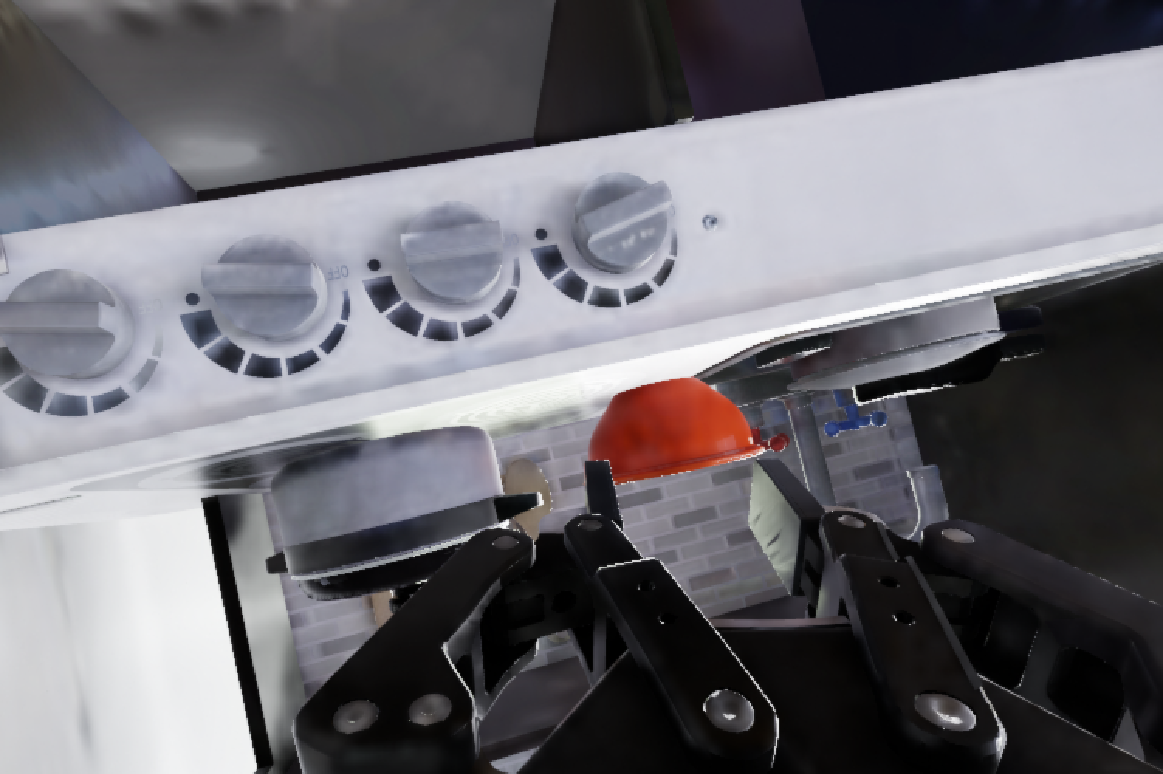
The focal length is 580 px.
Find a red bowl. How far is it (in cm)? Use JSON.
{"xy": [638, 429], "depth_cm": 31.8}
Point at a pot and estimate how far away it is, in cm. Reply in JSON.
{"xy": [400, 516], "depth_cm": 27.3}
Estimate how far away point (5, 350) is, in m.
0.219
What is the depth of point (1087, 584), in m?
0.098
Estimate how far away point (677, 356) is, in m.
0.257
